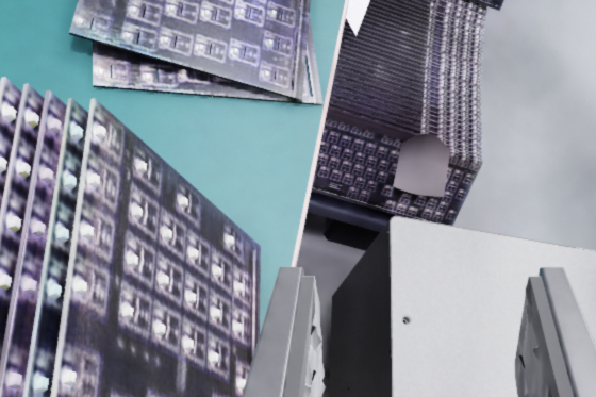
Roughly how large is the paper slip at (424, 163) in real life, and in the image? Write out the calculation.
Actual size ≈ 7.7 cm
Endpoints: (398, 159), (447, 168)
Size in the image = √((447 − 398)² + (168 − 159)²) = 50 px
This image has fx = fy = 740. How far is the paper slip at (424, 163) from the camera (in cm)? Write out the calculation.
Depth = focal length × actual size ÷ size in the image = 740 × 7.7 ÷ 50 = 114.0 cm
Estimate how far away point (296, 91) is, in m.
0.426
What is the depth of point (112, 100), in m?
0.389
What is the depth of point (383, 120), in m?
1.054
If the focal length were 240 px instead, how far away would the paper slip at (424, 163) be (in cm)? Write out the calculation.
Depth = focal length × actual size ÷ size in the image = 240 × 7.7 ÷ 50 = 37.0 cm
